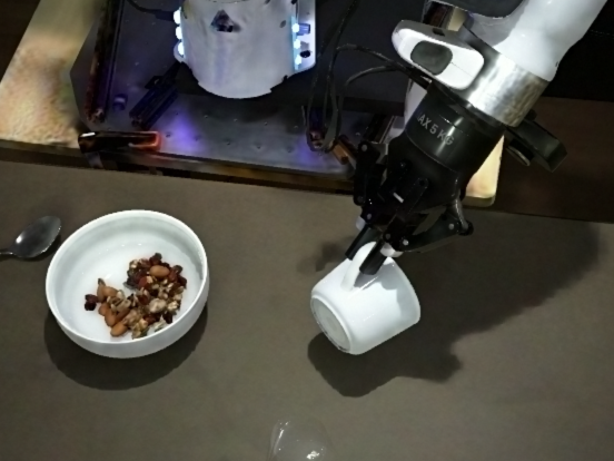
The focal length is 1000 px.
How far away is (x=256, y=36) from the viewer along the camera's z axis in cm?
120.1

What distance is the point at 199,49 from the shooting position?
4.065 ft

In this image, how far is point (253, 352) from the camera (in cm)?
101.6

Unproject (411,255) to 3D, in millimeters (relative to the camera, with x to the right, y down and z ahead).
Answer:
(112, 27, 1079)

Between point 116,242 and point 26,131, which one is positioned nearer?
point 116,242

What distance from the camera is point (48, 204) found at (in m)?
1.15

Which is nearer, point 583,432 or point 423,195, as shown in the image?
point 423,195

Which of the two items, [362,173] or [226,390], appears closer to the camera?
[362,173]

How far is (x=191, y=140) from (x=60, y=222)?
24.0 centimetres

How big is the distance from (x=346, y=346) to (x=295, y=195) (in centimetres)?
24.9

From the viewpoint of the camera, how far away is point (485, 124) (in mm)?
827

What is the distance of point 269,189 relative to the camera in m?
1.15

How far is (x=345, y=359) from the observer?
100.5cm

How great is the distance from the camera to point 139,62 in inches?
53.89

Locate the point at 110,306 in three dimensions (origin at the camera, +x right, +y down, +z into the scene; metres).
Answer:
(-0.203, 0.079, 1.033)

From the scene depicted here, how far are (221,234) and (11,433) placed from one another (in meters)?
0.31

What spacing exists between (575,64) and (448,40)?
180.9cm
